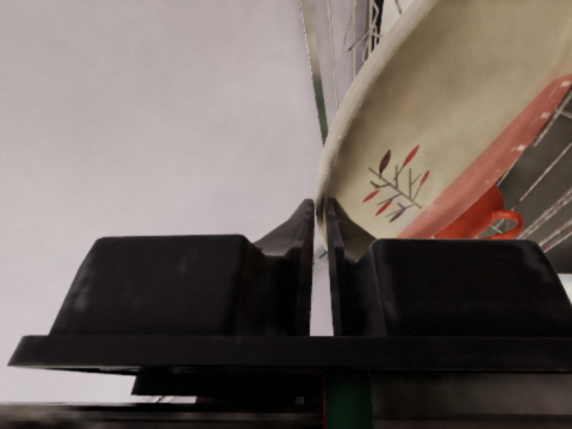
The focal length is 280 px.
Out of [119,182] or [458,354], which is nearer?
[458,354]

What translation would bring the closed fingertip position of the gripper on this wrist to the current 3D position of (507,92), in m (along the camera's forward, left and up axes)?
(0.016, -0.119, 0.066)

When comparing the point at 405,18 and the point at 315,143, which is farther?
the point at 315,143

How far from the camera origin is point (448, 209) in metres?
0.24

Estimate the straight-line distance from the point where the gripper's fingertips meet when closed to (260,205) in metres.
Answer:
0.37

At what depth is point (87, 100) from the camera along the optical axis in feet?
0.84

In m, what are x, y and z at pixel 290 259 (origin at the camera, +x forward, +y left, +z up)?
(0.074, -0.002, -0.012)

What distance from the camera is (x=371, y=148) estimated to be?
136 millimetres

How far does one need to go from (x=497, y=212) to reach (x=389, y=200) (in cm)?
23.3

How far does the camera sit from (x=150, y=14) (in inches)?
9.42

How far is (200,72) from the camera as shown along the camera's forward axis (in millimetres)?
292

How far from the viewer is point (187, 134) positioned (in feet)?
1.08

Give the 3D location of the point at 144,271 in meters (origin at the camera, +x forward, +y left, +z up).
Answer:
(0.036, 0.017, -0.007)

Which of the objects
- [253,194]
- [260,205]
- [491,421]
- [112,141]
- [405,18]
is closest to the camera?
[491,421]

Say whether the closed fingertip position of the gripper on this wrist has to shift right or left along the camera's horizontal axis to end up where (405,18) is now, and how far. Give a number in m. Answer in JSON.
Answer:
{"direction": "right", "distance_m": 0.024}

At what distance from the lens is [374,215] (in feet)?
0.60

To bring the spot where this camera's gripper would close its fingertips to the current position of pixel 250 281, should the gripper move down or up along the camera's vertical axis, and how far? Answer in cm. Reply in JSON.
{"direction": "down", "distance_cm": 1.9}

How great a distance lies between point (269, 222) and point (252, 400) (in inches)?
19.61

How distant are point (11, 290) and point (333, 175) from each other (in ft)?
1.25

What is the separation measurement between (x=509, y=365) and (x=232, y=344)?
0.03 meters

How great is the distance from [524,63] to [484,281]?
7.56 inches

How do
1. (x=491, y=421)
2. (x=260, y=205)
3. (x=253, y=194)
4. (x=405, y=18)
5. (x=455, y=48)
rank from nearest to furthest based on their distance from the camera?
(x=491, y=421)
(x=405, y=18)
(x=455, y=48)
(x=253, y=194)
(x=260, y=205)

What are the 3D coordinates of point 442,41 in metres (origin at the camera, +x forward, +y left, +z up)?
(0.111, -0.067, 0.074)

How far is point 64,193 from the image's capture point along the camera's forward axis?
0.30 meters

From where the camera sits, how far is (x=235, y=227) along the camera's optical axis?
0.50 meters

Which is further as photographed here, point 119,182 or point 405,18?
point 119,182

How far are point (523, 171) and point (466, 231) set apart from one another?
10.3 centimetres
